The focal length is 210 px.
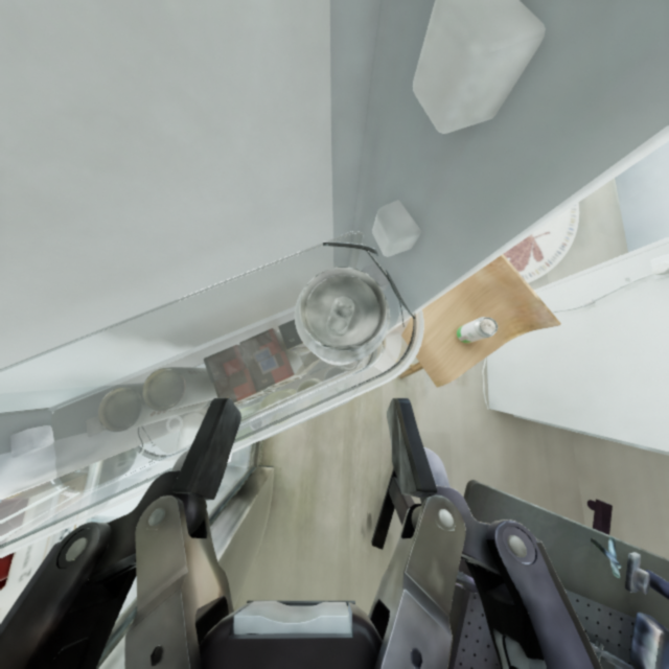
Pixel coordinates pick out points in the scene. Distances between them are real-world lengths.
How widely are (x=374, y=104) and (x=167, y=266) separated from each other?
0.145 metres

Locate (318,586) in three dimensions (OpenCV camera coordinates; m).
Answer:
(-0.087, 1.351, 1.098)

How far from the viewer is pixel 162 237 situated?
115 mm

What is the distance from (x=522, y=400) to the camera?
105.1 cm

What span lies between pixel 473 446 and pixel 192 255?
1.596 meters

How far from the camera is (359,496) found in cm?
117.5

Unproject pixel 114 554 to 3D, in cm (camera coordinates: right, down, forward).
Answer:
(-6.7, 6.7, 6.3)

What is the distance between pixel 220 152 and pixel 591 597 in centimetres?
104.8

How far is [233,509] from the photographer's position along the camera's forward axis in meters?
0.801

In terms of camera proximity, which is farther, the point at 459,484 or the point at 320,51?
the point at 459,484

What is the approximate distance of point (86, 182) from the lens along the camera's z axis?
0.080 meters

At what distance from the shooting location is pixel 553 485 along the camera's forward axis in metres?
1.186

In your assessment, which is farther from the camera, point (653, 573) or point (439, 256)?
point (653, 573)

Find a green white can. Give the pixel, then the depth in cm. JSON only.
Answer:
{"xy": [479, 330], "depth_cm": 63.0}

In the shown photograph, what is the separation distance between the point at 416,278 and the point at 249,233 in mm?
114

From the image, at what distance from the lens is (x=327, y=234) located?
174 mm

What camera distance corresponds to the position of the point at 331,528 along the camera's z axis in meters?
1.146

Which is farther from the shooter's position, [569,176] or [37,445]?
[37,445]
